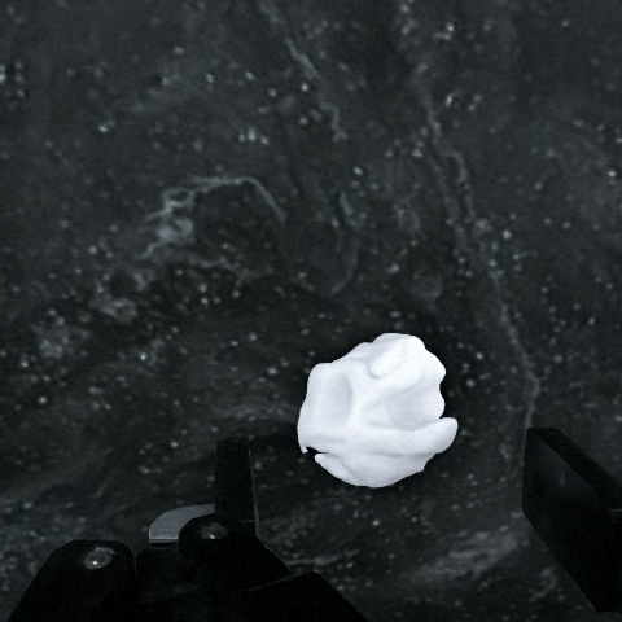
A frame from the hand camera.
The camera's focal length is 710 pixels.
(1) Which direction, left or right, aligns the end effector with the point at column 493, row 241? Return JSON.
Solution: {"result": "right"}
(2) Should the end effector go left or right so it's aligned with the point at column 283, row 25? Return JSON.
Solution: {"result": "left"}
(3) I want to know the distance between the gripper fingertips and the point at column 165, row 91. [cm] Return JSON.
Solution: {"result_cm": 9.8}
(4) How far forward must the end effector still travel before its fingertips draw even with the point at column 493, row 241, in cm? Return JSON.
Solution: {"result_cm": 1.7}
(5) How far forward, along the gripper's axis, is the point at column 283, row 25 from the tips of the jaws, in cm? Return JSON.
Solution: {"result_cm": 1.2}
